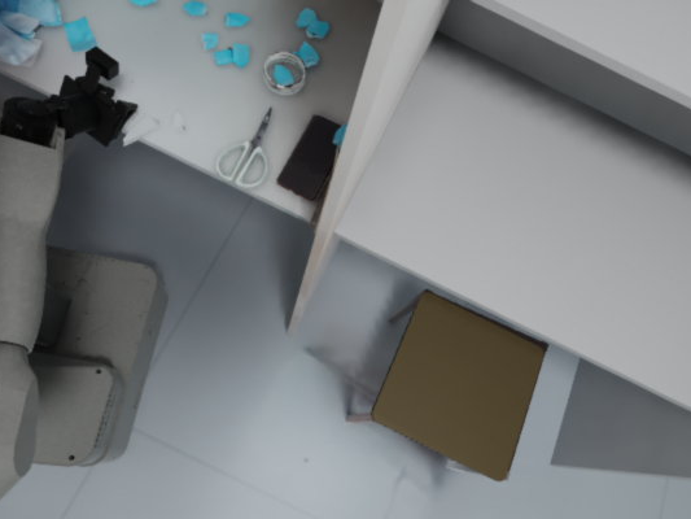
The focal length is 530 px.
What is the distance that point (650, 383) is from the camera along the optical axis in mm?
970

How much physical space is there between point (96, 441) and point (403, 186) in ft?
2.81

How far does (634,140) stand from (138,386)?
1336mm

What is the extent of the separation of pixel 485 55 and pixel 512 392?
800 millimetres

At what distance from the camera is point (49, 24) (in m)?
1.00

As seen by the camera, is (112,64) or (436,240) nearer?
(112,64)

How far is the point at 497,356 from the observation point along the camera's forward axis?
1.33 m

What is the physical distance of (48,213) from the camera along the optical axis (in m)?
0.68

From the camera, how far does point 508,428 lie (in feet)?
4.18

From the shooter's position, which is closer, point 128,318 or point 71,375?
point 71,375

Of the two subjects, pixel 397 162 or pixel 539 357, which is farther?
pixel 539 357

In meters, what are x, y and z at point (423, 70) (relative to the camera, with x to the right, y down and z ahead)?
(0.165, -0.400, 1.115)

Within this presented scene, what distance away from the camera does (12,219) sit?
64.9 cm

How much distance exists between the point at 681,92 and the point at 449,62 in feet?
1.67

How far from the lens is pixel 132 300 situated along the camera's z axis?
133.9 centimetres

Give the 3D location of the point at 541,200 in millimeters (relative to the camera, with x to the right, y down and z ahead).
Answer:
(395, -119, 1059)

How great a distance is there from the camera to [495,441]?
1.26 meters

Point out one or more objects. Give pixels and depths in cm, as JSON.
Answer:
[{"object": "scissors", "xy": [254, 149], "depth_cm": 98.2}, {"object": "pointed grey scrap", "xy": [143, 127], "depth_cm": 96.9}, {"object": "black phone", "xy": [305, 175], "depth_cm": 98.1}, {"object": "square stool", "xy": [466, 408], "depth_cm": 127.3}]
